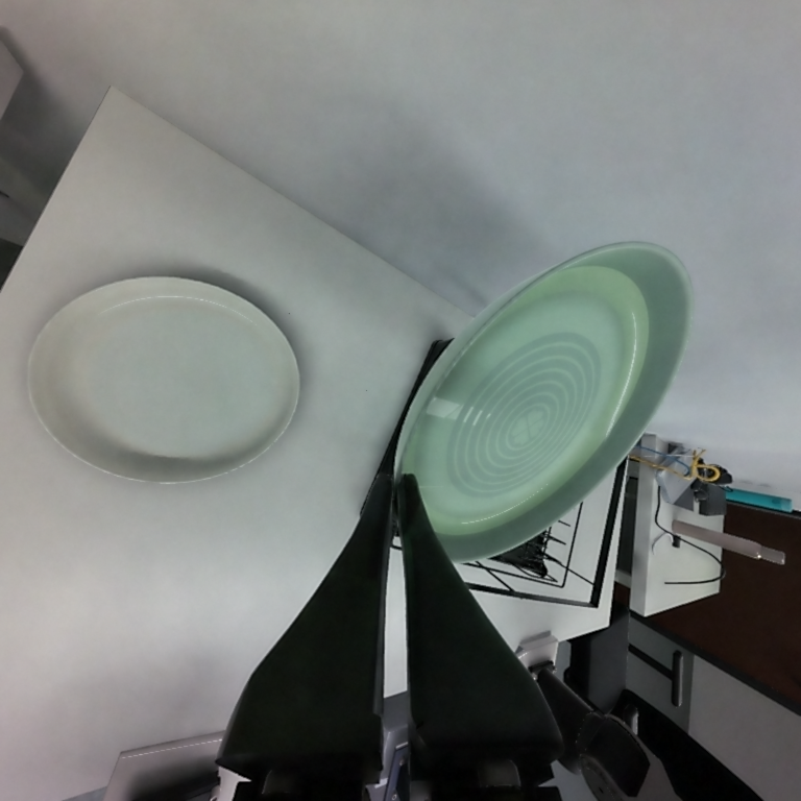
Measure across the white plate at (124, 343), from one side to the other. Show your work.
Physical size: about 18.3 cm
Opposite edges: (162, 276), (162, 483)
Apparent size = 483 - 276 = 207 px
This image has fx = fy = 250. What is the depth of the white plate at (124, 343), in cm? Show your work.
Depth = focal length * physical size / apparent size = 250 * 18.3 / 207 = 22.1 cm
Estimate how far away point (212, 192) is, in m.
0.256
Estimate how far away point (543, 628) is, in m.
0.541
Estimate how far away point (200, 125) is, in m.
0.235
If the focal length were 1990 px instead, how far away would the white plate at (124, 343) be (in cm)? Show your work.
Depth = focal length * physical size / apparent size = 1990 * 18.3 / 207 = 175.9 cm
